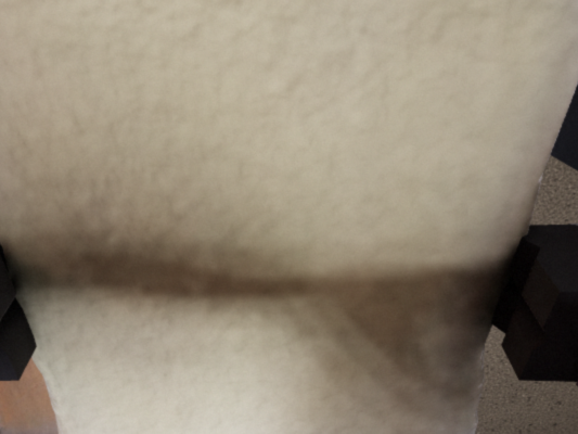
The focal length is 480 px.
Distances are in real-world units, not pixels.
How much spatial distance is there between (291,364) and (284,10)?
5.2cm

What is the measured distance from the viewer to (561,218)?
4.471 ft

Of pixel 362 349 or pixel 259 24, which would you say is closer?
pixel 259 24

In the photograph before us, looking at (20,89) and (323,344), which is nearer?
(20,89)

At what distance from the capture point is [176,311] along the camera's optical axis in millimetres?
69

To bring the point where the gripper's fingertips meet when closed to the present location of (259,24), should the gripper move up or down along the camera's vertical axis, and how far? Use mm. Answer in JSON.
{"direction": "up", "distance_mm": 26}

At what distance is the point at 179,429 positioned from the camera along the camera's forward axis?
0.276ft

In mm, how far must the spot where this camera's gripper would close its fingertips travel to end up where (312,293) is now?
15

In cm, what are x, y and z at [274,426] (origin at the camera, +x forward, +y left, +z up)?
(8.5, 0.3, -3.7)

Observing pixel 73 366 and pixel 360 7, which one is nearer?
pixel 360 7

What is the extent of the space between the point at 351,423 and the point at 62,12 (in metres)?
0.077

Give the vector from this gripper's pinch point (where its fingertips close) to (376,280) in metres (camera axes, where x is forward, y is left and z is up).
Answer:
(-0.012, -0.016, -0.003)

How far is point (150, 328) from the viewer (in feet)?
0.235

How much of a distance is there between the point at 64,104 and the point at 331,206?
33 mm

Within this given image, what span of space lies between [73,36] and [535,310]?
0.219 feet

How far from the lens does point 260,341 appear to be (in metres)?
0.073

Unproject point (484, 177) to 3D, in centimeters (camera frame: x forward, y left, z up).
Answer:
(6.1, -2.4, 0.5)

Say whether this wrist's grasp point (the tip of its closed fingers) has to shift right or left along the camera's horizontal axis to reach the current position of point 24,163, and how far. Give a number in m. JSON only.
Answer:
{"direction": "left", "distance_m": 0.029}

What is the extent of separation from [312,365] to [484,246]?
3.2 centimetres

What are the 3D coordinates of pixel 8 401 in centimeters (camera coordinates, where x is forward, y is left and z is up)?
(45.2, 26.9, -17.7)

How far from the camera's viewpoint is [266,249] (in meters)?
0.063

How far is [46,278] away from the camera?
6.7 centimetres

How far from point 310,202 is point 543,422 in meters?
2.001

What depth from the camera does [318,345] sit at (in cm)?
7.5

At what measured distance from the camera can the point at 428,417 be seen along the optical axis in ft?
0.288
